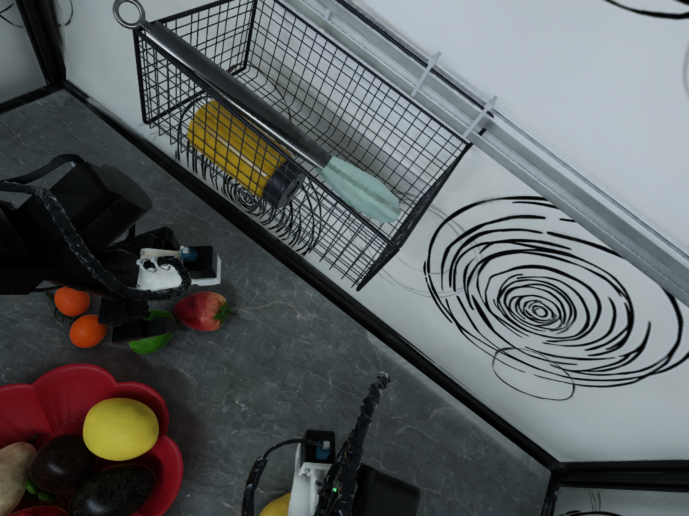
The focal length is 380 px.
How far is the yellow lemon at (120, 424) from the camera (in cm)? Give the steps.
Actual span ≈ 6.9 cm
Opposite edges: (120, 397), (120, 460)
Span in the image = 460 - 397 = 63 px
Distance = focal length · actual span / span in the image = 380 · 6.9 / 63 = 41.6 cm
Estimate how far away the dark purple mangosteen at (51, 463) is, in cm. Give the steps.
Actual span ≈ 5.7 cm
Opposite edges: (40, 447), (71, 490)
Span in the image = √((71 - 40)² + (490 - 447)²) = 53 px
Distance = focal length · actual span / span in the image = 380 · 5.7 / 53 = 40.9 cm
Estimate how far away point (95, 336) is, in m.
0.504
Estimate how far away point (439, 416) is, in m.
0.648
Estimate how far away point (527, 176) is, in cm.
35.7
